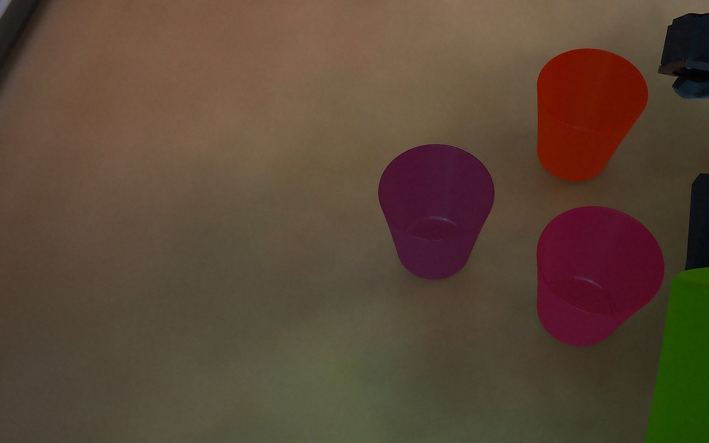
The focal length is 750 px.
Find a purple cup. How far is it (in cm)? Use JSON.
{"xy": [432, 242], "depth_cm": 49.1}
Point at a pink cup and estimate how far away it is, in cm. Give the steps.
Location: (612, 256)
Edge pixels: (600, 206), (600, 341)
Span in the image = 341 - 206 = 135 px
Actual span ≈ 9.3 cm
Depth = focal length * actual span / span in the image = 750 * 9.3 / 135 = 51.7 cm
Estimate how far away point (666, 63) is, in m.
0.33
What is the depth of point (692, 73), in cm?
32.1
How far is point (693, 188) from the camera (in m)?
0.38
